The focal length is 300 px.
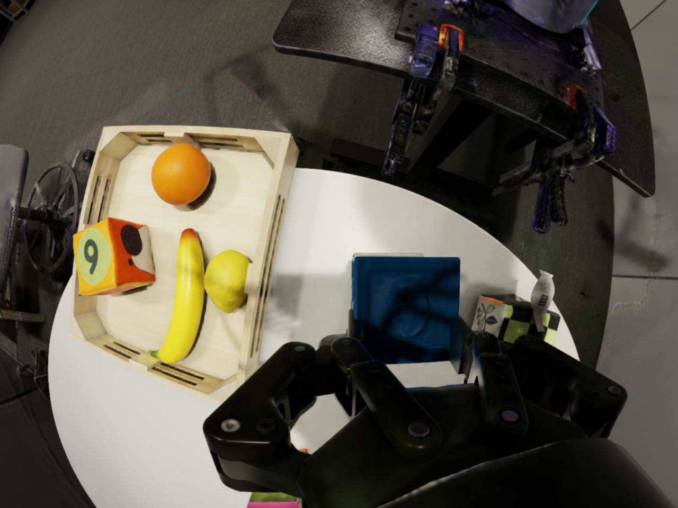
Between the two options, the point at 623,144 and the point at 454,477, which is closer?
the point at 454,477

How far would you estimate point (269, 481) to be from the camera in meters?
0.062

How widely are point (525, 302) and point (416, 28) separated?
33.2cm

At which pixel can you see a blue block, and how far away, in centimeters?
[427,293], 14.7 centimeters

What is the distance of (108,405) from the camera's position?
34.5 cm

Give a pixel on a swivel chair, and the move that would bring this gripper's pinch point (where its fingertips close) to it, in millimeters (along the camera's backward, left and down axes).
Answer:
[12,161], offset (-358, 1101, -341)

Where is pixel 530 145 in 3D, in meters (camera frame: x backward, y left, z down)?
(-1.057, -0.827, -0.468)

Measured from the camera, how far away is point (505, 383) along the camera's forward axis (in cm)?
7.6

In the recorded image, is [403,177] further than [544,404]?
Yes

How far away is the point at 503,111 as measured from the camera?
0.291m

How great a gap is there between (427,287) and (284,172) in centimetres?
20.5

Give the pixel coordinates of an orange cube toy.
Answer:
(100, 246)

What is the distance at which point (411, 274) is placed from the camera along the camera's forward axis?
0.484 feet

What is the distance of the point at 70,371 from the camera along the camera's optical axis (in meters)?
0.349

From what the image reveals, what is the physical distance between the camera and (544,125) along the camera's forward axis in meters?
0.281

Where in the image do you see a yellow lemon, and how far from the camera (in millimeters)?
(223,268), 281 millimeters

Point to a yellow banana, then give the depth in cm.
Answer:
(184, 299), 30.1 cm

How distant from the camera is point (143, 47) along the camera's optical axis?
115.2 centimetres

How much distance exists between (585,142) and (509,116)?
0.322ft

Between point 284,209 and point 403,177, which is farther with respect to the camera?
point 403,177

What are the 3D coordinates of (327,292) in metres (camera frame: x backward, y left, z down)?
(-0.335, 0.013, 0.044)

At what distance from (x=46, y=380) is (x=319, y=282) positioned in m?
1.833
